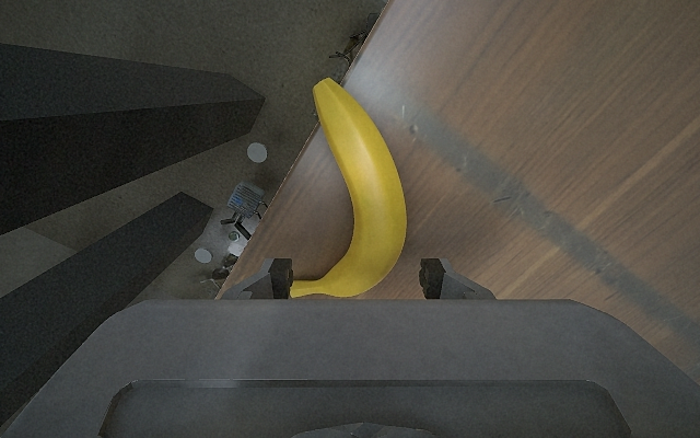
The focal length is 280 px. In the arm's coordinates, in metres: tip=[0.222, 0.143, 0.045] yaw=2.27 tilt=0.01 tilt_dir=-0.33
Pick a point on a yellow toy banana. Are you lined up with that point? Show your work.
Yellow toy banana: pixel (370, 152)
Going straight down, the gripper lands at: (355, 237)
Gap right in the image ≈ 0.008 m
Gap up in the image ≈ 0.064 m
Image right, in the arm's axes = (cos(yaw), sin(yaw)) = (cos(2.27), sin(2.27)) = (-0.644, 0.765)
Image up, in the arm's axes = (-sin(yaw), cos(yaw)) = (-0.765, -0.644)
Move = gap right × image right + gap up × image up = 0.008 × (-0.644, 0.765) + 0.064 × (-0.765, -0.644) = (-0.054, -0.035) m
New position = tip + move = (0.222, 0.143) + (-0.054, -0.035) = (0.168, 0.108) m
Length of the move = √((-0.054)² + (-0.035)²) = 0.064 m
Lined up (within 0.02 m)? 0.064 ≥ 0.02, so no
